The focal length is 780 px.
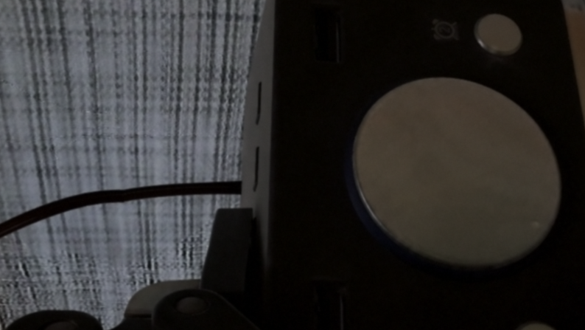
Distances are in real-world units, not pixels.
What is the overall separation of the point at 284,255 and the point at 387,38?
5.1 cm

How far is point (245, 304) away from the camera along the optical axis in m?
0.136

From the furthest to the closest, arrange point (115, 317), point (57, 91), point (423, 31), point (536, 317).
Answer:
point (115, 317) → point (57, 91) → point (423, 31) → point (536, 317)

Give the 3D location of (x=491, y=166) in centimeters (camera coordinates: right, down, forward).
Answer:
(3.7, 0.0, 14.5)

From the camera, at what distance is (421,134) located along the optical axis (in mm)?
146

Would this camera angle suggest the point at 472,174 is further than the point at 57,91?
No

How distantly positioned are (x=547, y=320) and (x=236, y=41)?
140 millimetres

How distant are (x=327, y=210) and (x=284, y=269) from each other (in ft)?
0.044

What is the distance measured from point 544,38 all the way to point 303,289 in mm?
76

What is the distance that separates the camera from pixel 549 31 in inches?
6.46

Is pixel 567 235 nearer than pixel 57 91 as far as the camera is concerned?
Yes

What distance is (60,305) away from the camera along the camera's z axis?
34.4cm

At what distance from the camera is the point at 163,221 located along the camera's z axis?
307mm

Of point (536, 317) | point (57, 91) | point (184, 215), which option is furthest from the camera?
point (184, 215)

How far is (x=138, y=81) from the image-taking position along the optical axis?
253 millimetres

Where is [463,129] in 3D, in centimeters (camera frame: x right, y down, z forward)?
(3.2, -0.7, 14.7)

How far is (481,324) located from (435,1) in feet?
0.223

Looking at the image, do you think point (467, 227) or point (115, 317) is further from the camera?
point (115, 317)

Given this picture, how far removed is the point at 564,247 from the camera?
0.143 meters

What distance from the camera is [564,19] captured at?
0.545 feet

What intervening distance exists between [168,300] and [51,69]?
151 millimetres

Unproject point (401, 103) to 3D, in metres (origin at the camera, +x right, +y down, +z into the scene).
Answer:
(0.021, -0.012, 0.148)

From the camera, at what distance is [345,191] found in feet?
0.467
